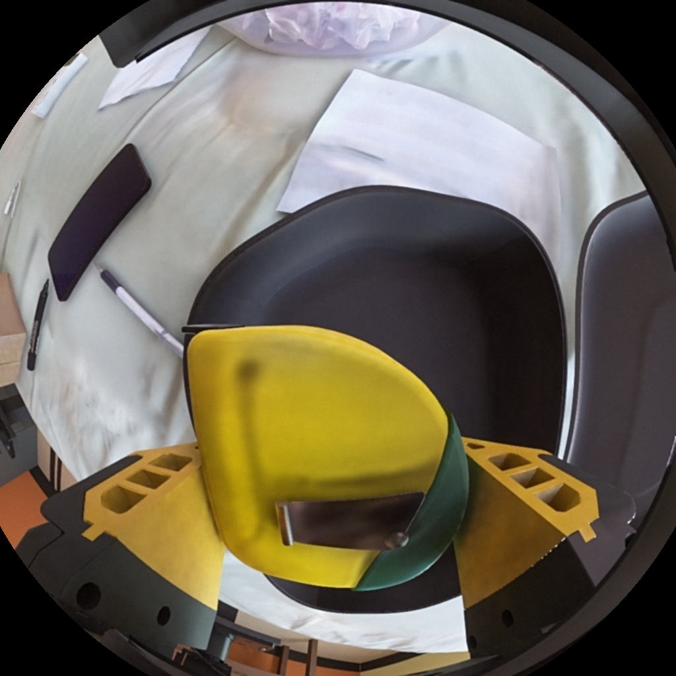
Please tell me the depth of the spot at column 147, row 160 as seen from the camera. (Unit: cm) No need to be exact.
16
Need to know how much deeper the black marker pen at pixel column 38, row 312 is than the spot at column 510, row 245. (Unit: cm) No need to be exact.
5
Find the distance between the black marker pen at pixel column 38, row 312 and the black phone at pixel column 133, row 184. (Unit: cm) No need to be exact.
21
